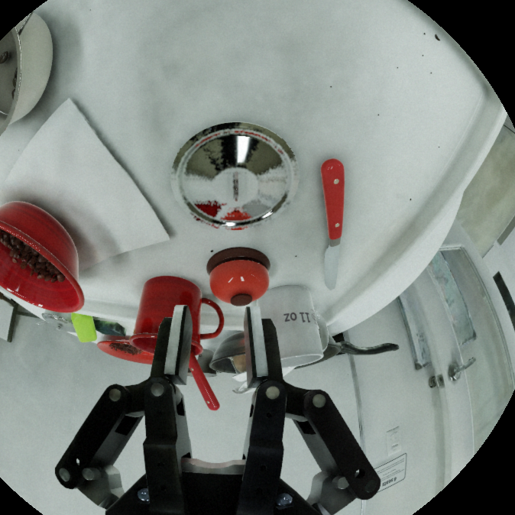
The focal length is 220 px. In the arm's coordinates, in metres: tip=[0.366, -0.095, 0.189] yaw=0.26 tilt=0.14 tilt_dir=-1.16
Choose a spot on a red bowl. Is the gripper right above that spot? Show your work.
Red bowl: pixel (26, 223)
Where the gripper would land: (218, 205)
Offset right in the picture ≈ -0.160 m
Offset up in the picture ≈ 0.028 m, after correcting for the viewing angle (in raw pixels, the point is below the landing spot)
Picture right, in the arm's axes = (cos(yaw), sin(yaw)) = (cos(0.26), sin(0.26)) = (0.966, 0.257)
Picture up, in the arm's axes = (-sin(yaw), cos(yaw)) = (-0.257, 0.966)
Move = offset right × picture right + offset up × picture up = -0.160 × (0.966, 0.257) + 0.028 × (-0.257, 0.966) = (-0.162, -0.014) m
Goal = tip + move = (0.366, -0.095) + (-0.162, -0.014) = (0.204, -0.109) m
Length of the move = √((-0.162)² + (-0.014)²) = 0.163 m
Lined up (within 0.02 m)? 0.163 ≥ 0.02, so no
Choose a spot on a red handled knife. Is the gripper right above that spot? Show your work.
Red handled knife: pixel (331, 192)
Where the gripper would land: (218, 205)
Offset right in the picture ≈ 0.087 m
Offset up in the picture ≈ 0.021 m
Picture right, in the arm's axes = (cos(yaw), sin(yaw)) = (cos(0.26), sin(0.26)) = (0.966, 0.257)
Picture up, in the arm's axes = (-sin(yaw), cos(yaw)) = (-0.257, 0.966)
Move = offset right × picture right + offset up × picture up = 0.087 × (0.966, 0.257) + 0.021 × (-0.257, 0.966) = (0.079, 0.043) m
Goal = tip + move = (0.366, -0.095) + (0.079, 0.043) = (0.445, -0.052) m
Length of the move = √(0.079² + 0.043²) = 0.090 m
Lined up (within 0.02 m)? 0.090 ≥ 0.02, so no
